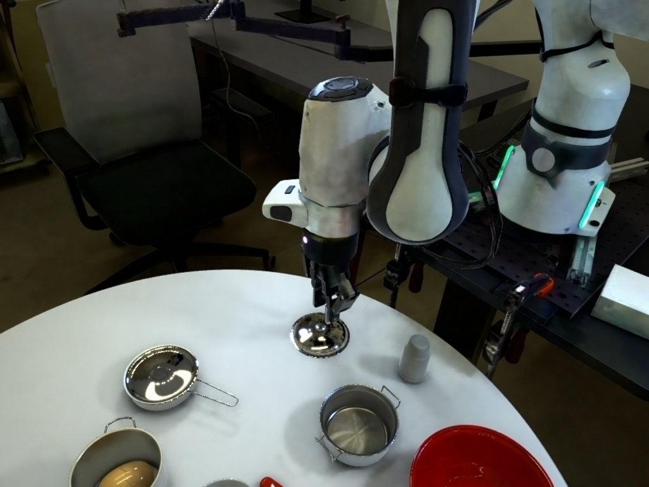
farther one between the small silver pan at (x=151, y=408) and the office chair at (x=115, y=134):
the office chair
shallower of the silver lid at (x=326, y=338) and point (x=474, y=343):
the silver lid at (x=326, y=338)
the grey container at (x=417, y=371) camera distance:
68.3 centimeters
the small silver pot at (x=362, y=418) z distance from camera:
65.2 centimeters
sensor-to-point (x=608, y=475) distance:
136.5 centimeters
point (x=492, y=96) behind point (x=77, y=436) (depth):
104.2 centimeters
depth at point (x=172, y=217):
146.9 centimeters
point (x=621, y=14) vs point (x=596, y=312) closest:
point (x=621, y=14)
